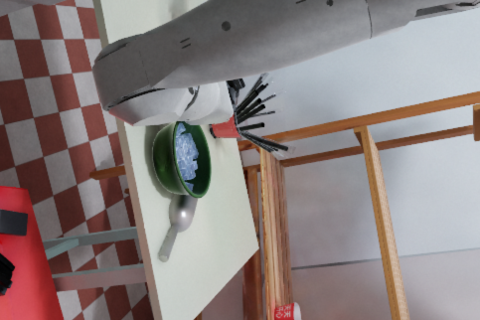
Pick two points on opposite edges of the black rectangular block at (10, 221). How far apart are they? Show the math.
Actual size ~ 4.6 cm
Edge pixels: (9, 235), (11, 210)
Apparent size = sqrt((11 - 9)**2 + (235 - 210)**2) = 25 px
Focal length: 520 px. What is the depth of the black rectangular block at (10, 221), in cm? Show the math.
Depth = focal length * actual size / apparent size = 520 * 4.6 / 25 = 95.7 cm
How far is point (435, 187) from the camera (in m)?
2.096
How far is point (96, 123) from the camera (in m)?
2.167
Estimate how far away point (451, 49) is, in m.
2.070
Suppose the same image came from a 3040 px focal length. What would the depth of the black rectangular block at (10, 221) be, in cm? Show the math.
Depth = focal length * actual size / apparent size = 3040 * 4.6 / 25 = 559.4 cm
